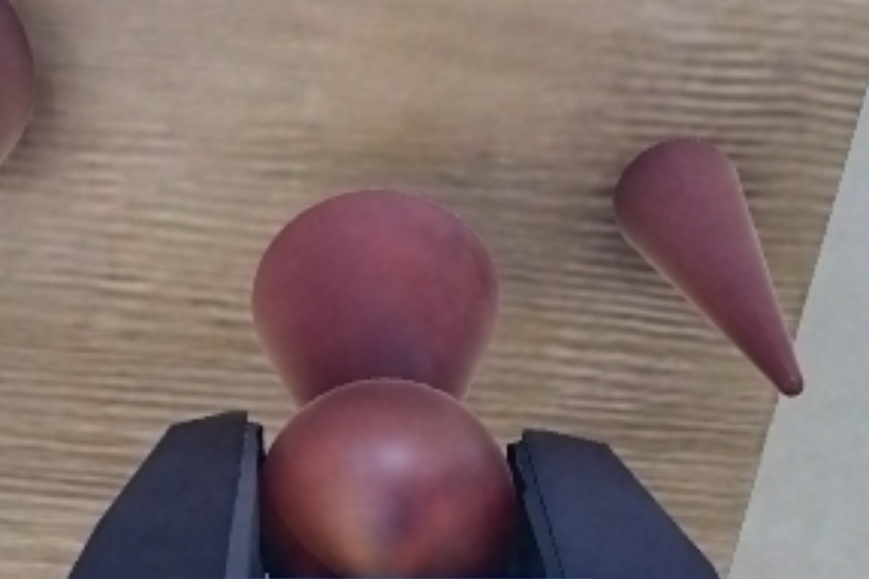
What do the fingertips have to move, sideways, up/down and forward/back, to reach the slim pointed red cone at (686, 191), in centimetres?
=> The fingertips need to go 5.6 centimetres to the right, 0.8 centimetres up and 8.1 centimetres forward.
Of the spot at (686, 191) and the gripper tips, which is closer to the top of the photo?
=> The spot at (686, 191) is nearer the top of the photo than the gripper tips.
